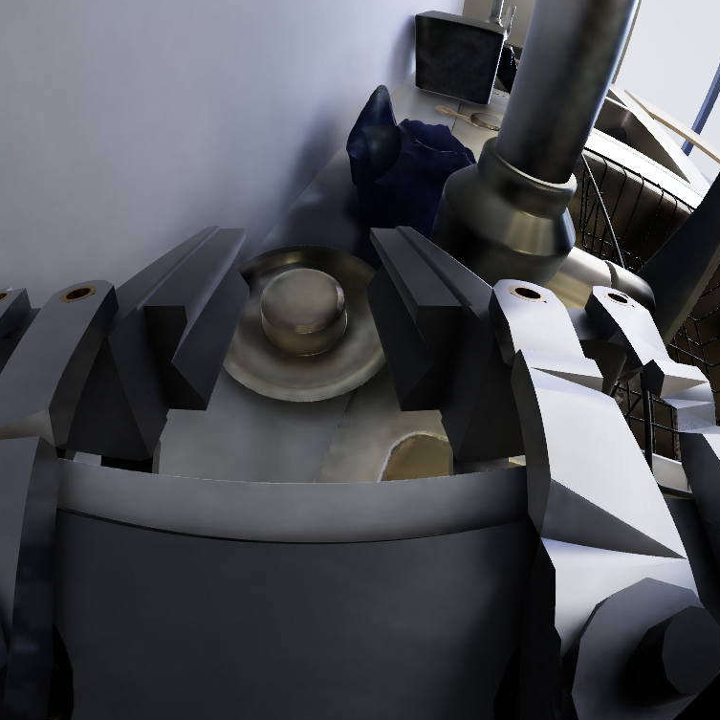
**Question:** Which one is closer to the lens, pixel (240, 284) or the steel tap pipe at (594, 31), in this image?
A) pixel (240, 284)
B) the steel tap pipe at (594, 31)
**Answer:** B

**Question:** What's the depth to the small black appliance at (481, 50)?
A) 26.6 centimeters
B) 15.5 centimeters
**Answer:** A

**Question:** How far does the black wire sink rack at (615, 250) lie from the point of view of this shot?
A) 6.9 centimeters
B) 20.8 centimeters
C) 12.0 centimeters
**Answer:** B

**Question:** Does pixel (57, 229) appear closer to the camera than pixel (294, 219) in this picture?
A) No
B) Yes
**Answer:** B

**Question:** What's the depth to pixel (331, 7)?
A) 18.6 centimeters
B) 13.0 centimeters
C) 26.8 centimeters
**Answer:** B

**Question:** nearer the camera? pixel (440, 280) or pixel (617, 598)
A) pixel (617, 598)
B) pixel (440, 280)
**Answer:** A

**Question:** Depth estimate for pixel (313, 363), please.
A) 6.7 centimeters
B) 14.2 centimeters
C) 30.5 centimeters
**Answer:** B

